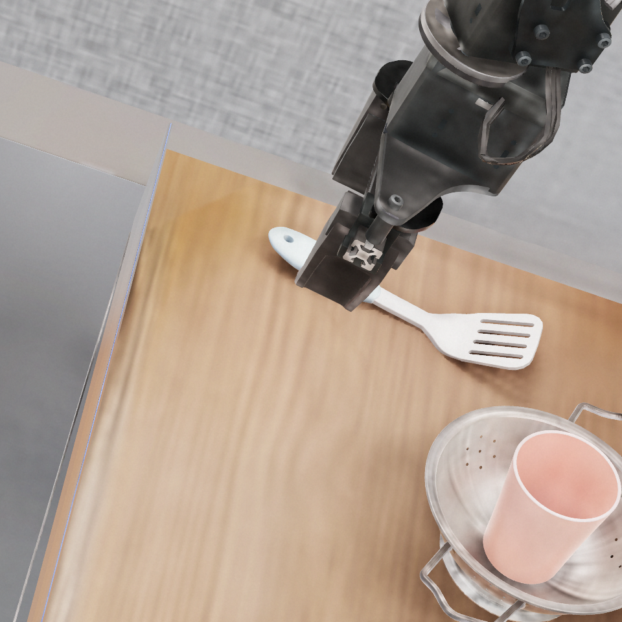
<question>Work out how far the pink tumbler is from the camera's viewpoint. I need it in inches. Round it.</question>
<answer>About 32 inches.</answer>
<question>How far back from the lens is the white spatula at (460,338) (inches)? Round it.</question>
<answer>About 35 inches.</answer>
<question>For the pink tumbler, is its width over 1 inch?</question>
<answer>Yep.</answer>
